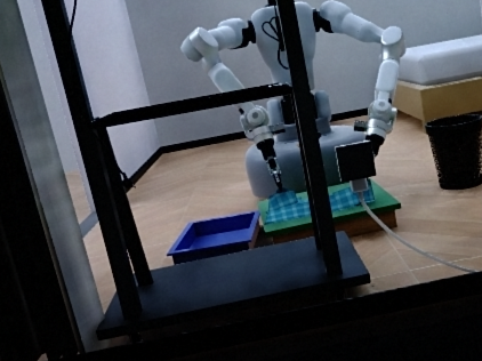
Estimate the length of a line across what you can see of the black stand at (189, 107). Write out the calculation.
True size ≈ 56.5 cm
Edges: (74, 129), (310, 86)
Apparent size = √((310 − 74)² + (129 − 86)²) = 240 px
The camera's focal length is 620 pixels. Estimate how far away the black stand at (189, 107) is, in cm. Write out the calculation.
Distance = focal length × true size ÷ apparent size = 620 × 56.5 ÷ 240 = 146.0 cm
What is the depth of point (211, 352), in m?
1.517
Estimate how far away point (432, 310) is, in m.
1.529
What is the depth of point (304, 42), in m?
2.623
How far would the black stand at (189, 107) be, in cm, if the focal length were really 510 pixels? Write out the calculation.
Distance = focal length × true size ÷ apparent size = 510 × 56.5 ÷ 240 = 120.1 cm
